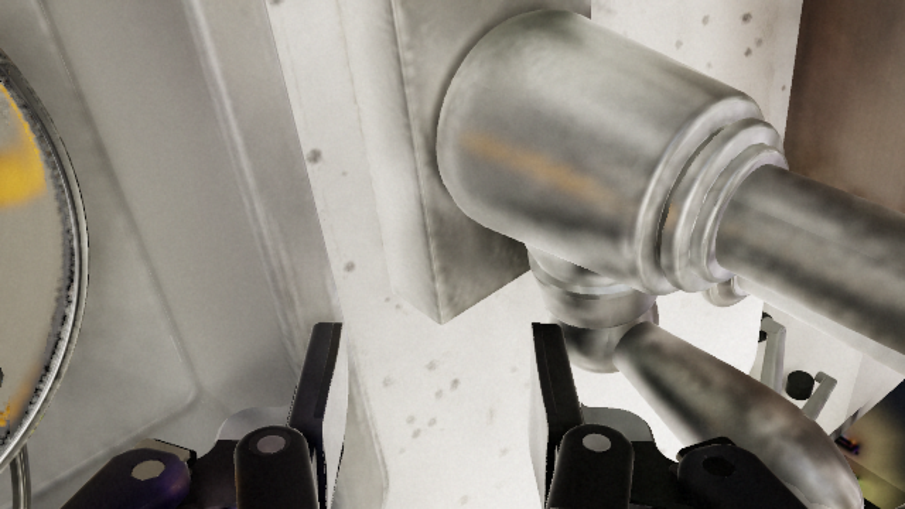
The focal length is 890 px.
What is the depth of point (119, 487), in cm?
13.7
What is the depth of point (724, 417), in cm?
16.6
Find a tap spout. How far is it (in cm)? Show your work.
Position in the image: (863, 283)
Endpoints: (803, 306), (856, 195)
Size in the image = sqrt((856 - 803)**2 + (306 - 195)**2) = 123 px
True size ~ 1.9 cm
Distance = focal length * true size / size in the image = 890 * 1.9 / 123 = 13.7 cm
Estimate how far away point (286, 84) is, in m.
0.171
